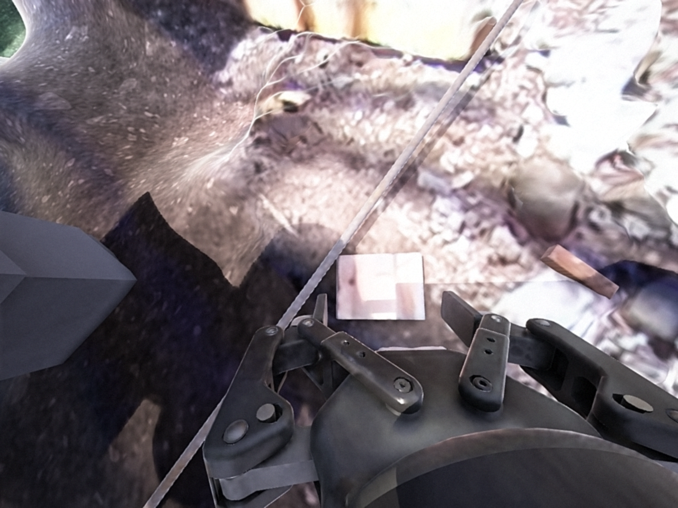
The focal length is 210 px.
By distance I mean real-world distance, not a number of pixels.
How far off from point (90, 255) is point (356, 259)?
0.296 metres

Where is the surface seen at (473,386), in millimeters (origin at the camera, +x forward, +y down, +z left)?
(65, 42, -42)

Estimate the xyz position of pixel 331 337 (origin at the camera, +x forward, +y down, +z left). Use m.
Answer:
(0.091, 0.037, 0.003)

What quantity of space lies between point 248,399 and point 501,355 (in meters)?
0.091

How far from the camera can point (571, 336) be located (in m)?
0.093

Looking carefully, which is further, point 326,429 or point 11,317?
point 11,317

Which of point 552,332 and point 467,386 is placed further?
point 552,332

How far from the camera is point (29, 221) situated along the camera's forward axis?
0.217 m

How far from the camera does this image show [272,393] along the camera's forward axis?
7.0cm

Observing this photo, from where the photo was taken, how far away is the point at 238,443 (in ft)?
0.182

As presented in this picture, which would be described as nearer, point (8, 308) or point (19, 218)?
point (8, 308)

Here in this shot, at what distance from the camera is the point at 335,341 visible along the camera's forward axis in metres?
0.089

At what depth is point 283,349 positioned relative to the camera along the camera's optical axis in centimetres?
10.3

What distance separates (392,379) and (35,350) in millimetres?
338

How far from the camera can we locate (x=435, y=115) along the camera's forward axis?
0.188 meters

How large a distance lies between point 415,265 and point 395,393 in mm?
126

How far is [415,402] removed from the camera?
0.062m

